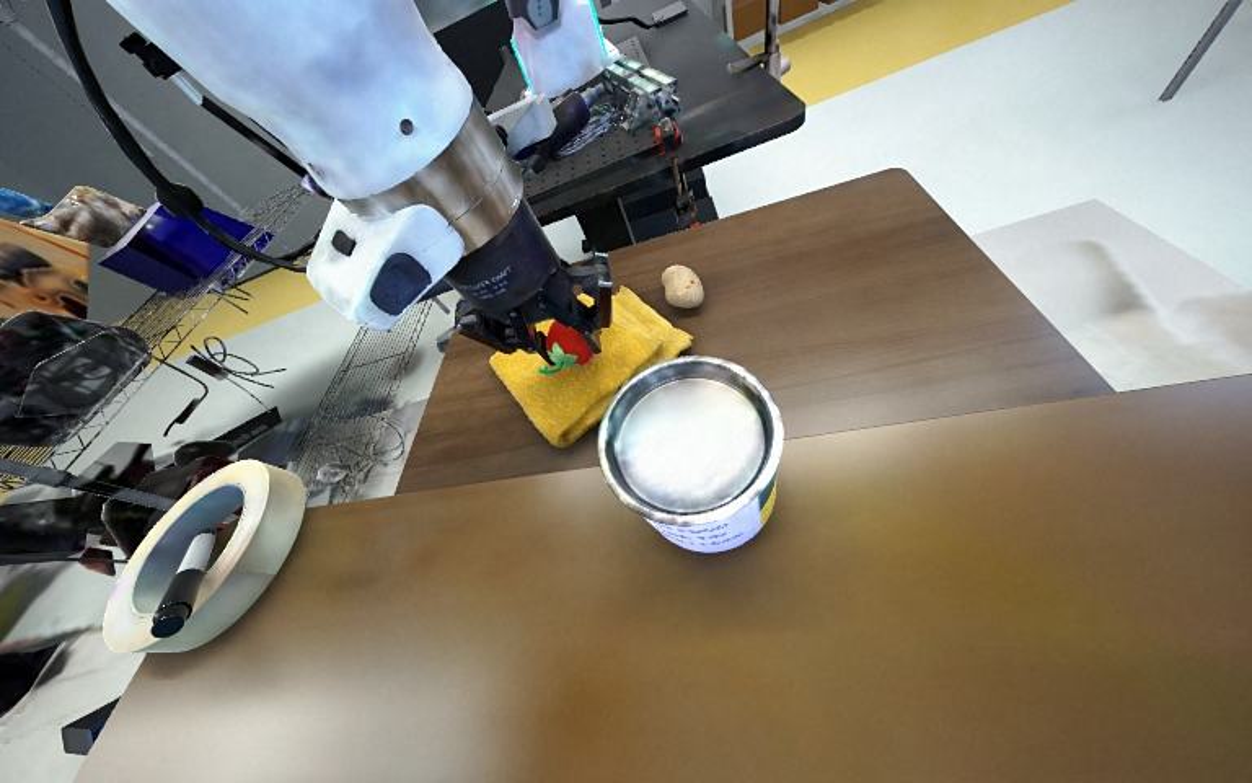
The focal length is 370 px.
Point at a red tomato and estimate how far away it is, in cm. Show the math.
Pixel: (563, 351)
Edges: (546, 346), (594, 358)
Apparent size = √((594 − 546)² + (358 − 346)²) = 49 px
True size ≈ 5.0 cm
Depth = focal length × true size ÷ apparent size = 370 × 5.0 ÷ 49 = 37.8 cm
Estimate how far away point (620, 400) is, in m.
0.15
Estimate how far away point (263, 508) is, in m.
0.23
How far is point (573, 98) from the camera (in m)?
0.55
